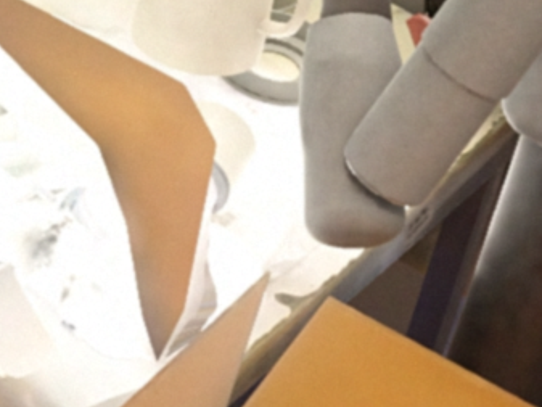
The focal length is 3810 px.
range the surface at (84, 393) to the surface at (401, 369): 0.36 m
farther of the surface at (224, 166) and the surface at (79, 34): The surface at (224, 166)
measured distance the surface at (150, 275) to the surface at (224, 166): 0.50 m
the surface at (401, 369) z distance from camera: 3.48 m
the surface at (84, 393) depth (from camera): 3.26 m
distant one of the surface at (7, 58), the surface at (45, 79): The surface at (7, 58)
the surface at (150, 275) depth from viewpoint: 3.12 m
